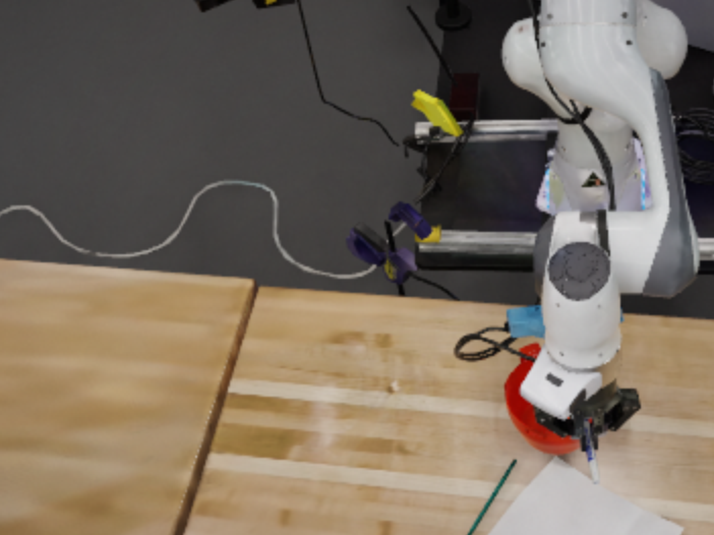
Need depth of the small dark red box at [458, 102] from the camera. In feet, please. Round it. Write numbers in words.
Eight feet.
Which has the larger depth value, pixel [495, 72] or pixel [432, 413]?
Pixel [495, 72].
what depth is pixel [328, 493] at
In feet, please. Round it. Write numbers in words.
Seven feet.
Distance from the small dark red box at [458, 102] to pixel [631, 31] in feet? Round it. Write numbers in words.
Three feet.
